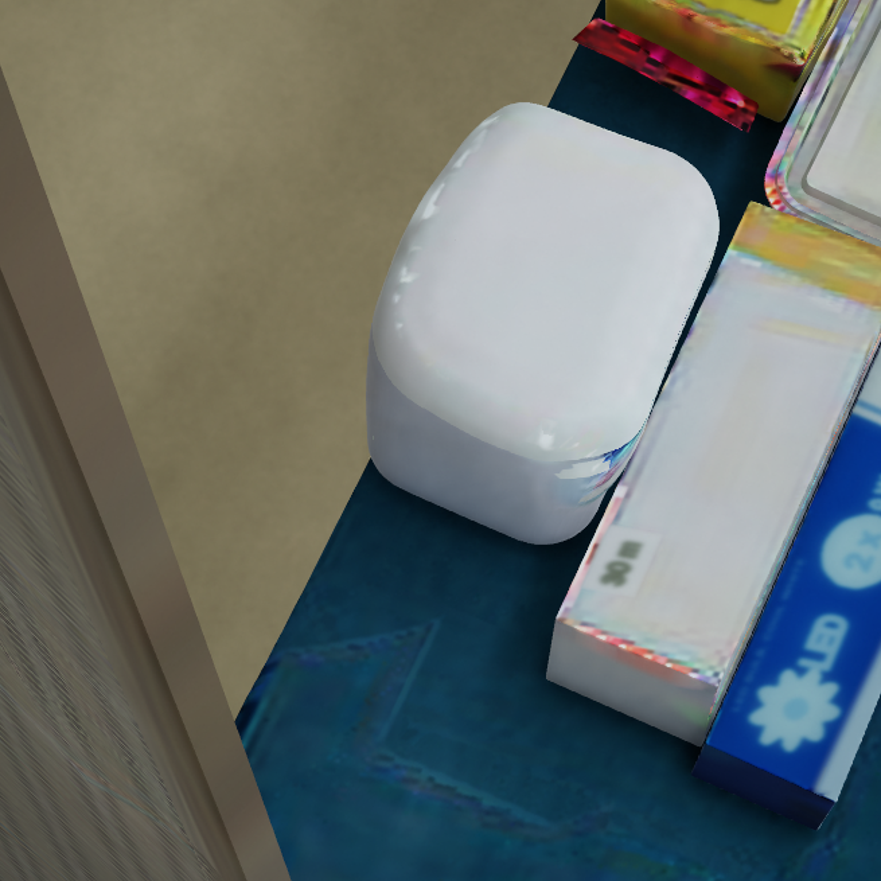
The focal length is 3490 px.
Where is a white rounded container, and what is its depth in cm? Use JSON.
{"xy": [537, 291], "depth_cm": 136.0}
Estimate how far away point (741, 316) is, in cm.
142.5
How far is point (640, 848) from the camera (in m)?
1.394
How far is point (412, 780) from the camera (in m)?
1.396
